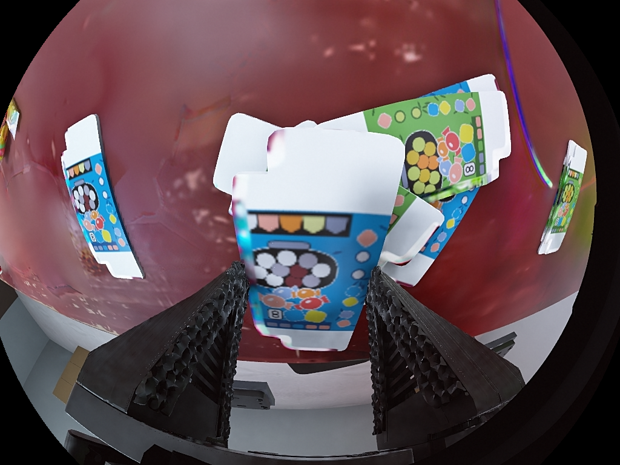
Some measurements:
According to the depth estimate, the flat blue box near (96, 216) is 0.120 meters from the camera.
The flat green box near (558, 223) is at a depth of 0.141 meters.
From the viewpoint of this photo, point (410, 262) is 0.148 meters away.
